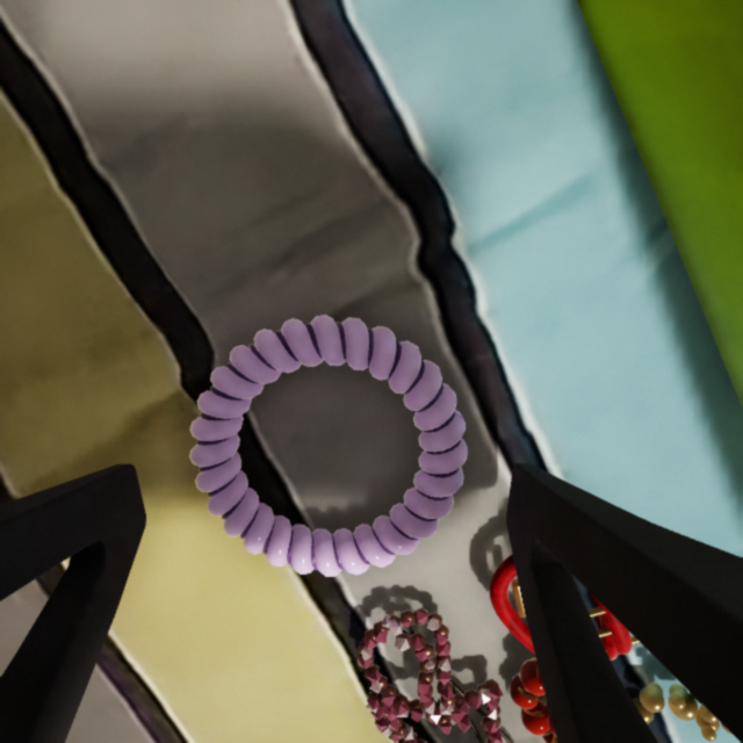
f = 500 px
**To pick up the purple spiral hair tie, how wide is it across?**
That'd be about 52 mm.

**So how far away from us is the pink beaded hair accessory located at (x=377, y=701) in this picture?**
Maybe 114 mm.

